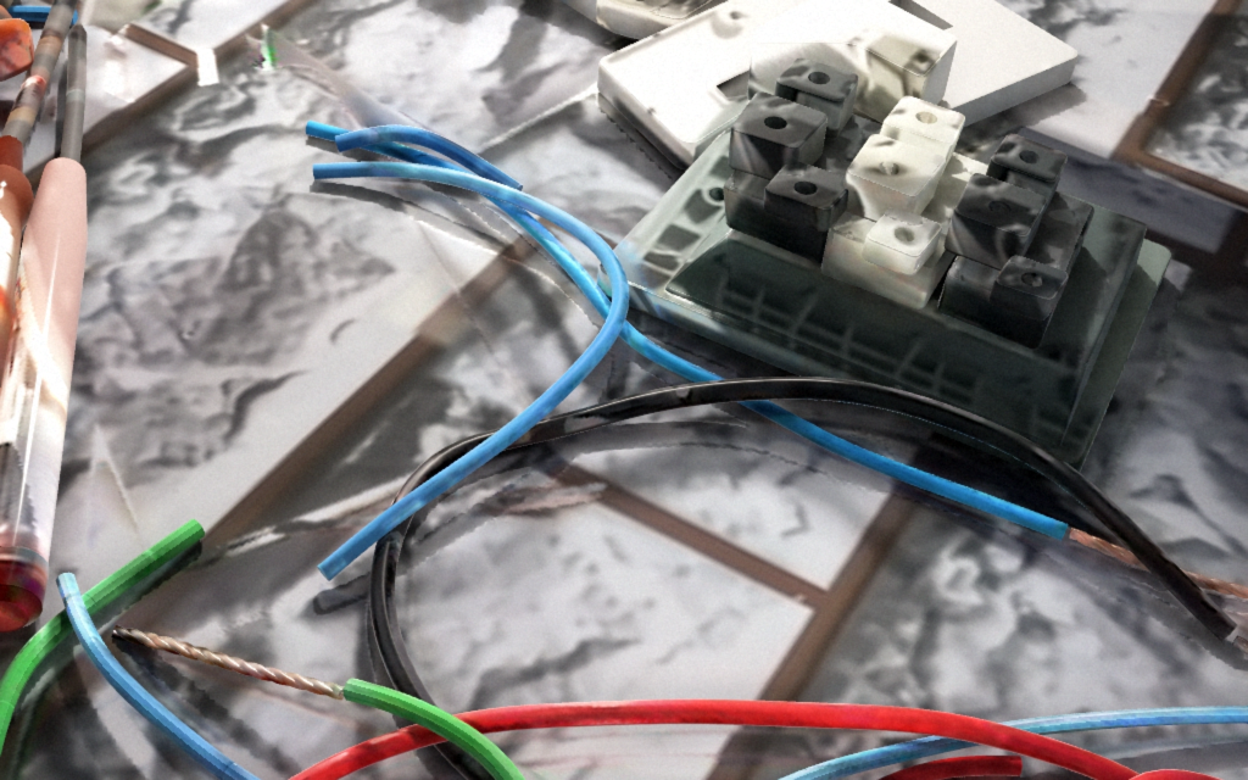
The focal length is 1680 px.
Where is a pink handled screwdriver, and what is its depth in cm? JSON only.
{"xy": [46, 251], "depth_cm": 30.7}
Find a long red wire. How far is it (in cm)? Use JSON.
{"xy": [1041, 747], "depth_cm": 25.4}
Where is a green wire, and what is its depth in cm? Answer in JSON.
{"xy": [352, 691], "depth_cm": 24.6}
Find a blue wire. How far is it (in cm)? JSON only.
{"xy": [1042, 522], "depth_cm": 29.6}
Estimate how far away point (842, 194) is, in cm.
31.0
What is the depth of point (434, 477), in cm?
28.3
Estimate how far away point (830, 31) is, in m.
0.36
